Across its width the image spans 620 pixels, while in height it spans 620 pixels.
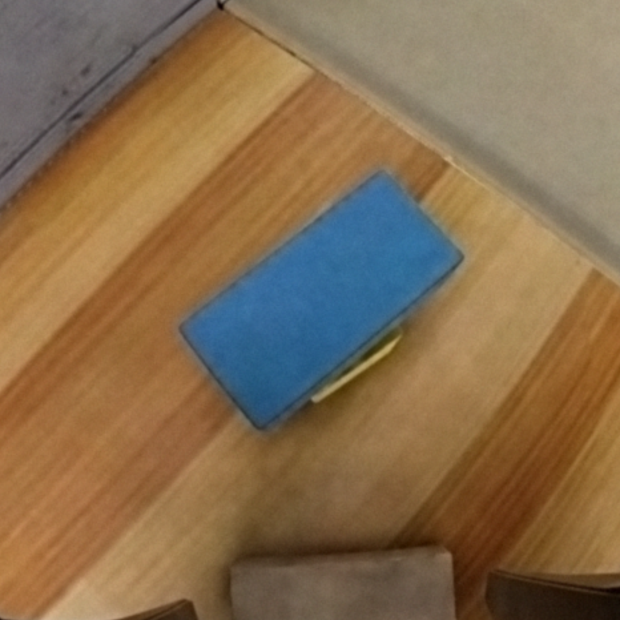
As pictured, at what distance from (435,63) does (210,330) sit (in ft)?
0.450

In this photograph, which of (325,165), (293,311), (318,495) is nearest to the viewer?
(293,311)

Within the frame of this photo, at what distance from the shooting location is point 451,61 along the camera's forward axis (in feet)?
0.665

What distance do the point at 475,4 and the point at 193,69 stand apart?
0.369ft

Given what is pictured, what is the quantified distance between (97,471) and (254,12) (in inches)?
6.68

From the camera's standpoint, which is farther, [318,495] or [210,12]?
[210,12]

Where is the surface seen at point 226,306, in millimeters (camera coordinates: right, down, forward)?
(-17, -1, 127)

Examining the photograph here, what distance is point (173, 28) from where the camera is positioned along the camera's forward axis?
196 millimetres

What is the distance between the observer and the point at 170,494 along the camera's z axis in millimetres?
171

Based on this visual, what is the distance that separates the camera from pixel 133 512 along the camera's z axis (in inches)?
6.68

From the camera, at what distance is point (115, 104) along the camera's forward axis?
0.199 metres

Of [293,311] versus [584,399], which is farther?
[584,399]

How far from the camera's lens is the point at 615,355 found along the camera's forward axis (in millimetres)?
179

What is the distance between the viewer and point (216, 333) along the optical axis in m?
0.126

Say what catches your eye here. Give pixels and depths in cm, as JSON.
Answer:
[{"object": "plain wooden flat block", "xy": [355, 599], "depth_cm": 15.1}, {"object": "blue block", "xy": [363, 253], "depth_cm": 12.9}]

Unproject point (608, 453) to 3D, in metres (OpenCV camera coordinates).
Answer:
(0.092, 0.048, 0.172)

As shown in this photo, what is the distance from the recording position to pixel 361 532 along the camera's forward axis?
0.169m

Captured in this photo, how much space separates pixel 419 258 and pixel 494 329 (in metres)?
0.064
